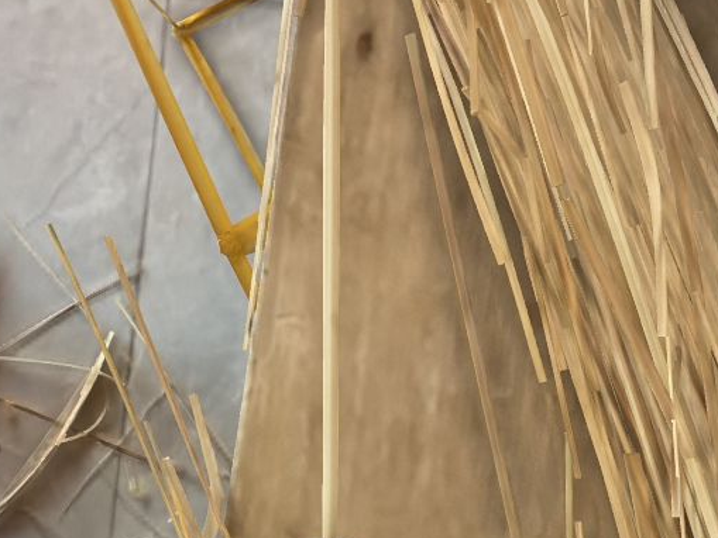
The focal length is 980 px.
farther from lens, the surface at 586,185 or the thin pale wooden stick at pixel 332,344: The surface at 586,185.
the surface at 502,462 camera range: 28.9 centimetres.
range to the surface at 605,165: 28.7 centimetres.
